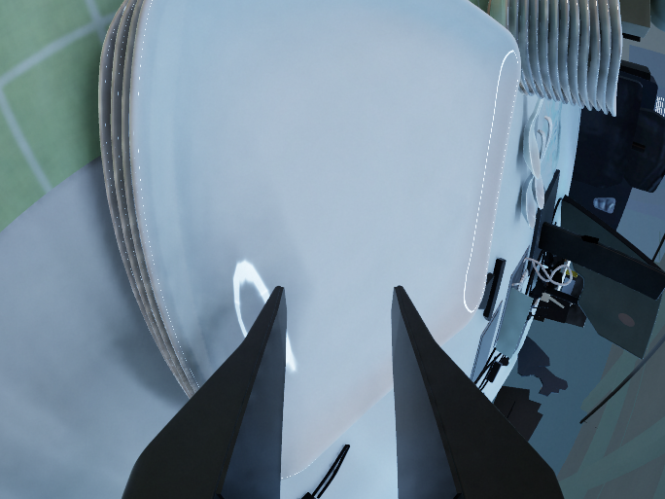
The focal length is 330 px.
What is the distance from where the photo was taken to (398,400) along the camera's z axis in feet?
0.312

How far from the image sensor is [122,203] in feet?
0.249

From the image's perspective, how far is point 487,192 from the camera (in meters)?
0.229

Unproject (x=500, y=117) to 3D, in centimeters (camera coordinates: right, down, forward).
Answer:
(11.8, -9.4, 19.9)

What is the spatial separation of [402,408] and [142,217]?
0.088 metres

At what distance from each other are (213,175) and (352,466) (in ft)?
1.368

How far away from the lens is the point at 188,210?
8.5cm

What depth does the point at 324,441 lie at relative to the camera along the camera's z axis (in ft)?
0.544

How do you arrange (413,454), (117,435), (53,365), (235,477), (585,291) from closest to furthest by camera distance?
1. (235,477)
2. (413,454)
3. (53,365)
4. (117,435)
5. (585,291)

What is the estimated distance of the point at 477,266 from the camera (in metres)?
0.252

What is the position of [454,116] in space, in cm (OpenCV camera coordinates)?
(7.1, -7.8, 17.3)

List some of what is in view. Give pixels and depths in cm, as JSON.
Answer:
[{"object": "spoon", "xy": [534, 165], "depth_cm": 39.2}]

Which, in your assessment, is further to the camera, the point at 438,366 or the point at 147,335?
the point at 147,335

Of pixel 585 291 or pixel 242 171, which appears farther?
pixel 585 291

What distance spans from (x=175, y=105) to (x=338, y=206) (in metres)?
0.078

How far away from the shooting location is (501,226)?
423 millimetres

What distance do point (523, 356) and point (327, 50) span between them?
1983 millimetres

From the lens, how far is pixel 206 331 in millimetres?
102
